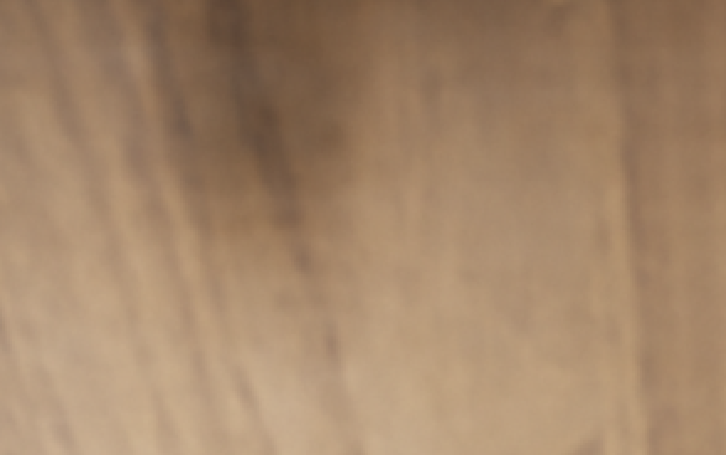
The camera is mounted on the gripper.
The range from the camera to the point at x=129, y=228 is 6 in.
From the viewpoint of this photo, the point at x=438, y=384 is 7 in away.
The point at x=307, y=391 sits 7 in from the camera.
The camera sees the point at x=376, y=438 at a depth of 7 in.
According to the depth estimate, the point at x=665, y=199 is 6 in from the camera.
